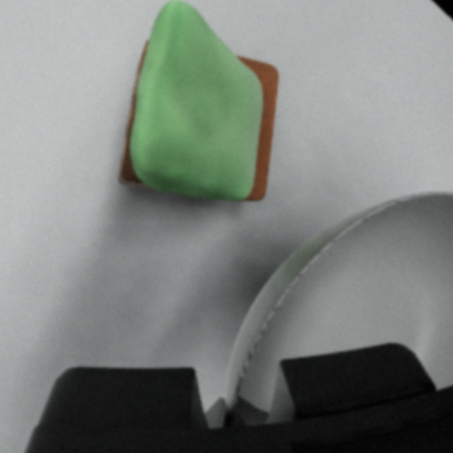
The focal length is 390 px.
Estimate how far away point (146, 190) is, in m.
0.25
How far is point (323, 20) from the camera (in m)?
0.31
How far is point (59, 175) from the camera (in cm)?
23.2
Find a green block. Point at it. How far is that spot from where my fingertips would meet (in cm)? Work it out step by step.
Where the fingertips would meet: pixel (229, 404), depth ~ 14.1 cm
Green block: pixel (202, 115), depth ~ 16.6 cm
Forward = object depth - fingertip depth = 16.6 - 14.1 = 2.5 cm
Right of the fingertips ~ -1.2 cm
Down from the fingertips ~ -12.1 cm
Straight-line distance = sqrt(forward**2 + right**2 + down**2) = sqrt(2.5**2 + (-1.2)**2 + (-12.1)**2) = 12.4 cm
